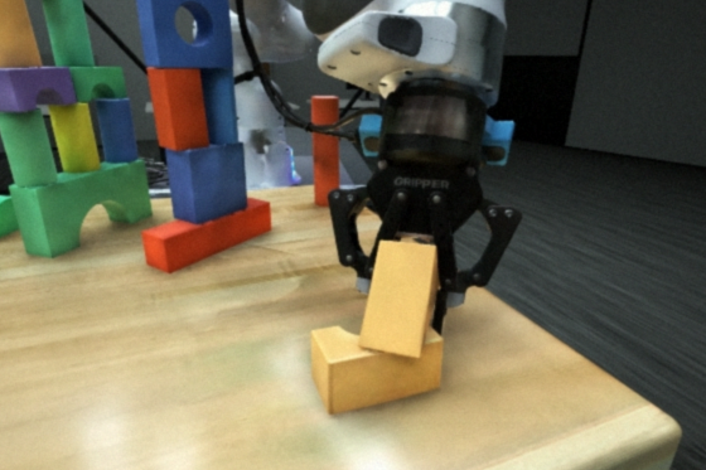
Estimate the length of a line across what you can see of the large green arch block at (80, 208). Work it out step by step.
True size ≈ 15.0 cm
Edges: (19, 224), (148, 192)
Apparent size = √((148 - 19)² + (224 - 192)²) = 133 px
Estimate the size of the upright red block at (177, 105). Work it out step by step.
True size ≈ 7.5 cm
Edges: (173, 68), (183, 149)
Apparent size = √((183 - 173)² + (149 - 68)²) = 82 px
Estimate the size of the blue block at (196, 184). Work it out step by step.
True size ≈ 8.1 cm
Edges: (170, 187), (245, 179)
Apparent size = √((245 - 170)² + (187 - 179)²) = 75 px
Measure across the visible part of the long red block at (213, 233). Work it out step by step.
True size ≈ 15.2 cm
Edges: (145, 256), (270, 214)
Apparent size = √((270 - 145)² + (256 - 214)²) = 132 px
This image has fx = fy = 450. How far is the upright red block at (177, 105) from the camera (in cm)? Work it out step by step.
Depth = focal length · true size / apparent size = 450 · 7.5 / 82 = 41.2 cm
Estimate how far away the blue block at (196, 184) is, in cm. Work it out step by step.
Depth = focal length · true size / apparent size = 450 · 8.1 / 75 = 48.6 cm
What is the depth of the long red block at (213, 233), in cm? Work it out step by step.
Depth = focal length · true size / apparent size = 450 · 15.2 / 132 = 51.8 cm
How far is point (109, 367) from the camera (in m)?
0.31
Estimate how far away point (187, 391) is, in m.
0.29
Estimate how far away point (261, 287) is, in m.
0.42
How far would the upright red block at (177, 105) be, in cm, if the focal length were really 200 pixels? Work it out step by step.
Depth = focal length · true size / apparent size = 200 · 7.5 / 82 = 18.3 cm
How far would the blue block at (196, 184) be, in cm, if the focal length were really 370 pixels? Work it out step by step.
Depth = focal length · true size / apparent size = 370 · 8.1 / 75 = 40.0 cm
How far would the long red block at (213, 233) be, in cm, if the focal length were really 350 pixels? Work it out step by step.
Depth = focal length · true size / apparent size = 350 · 15.2 / 132 = 40.3 cm
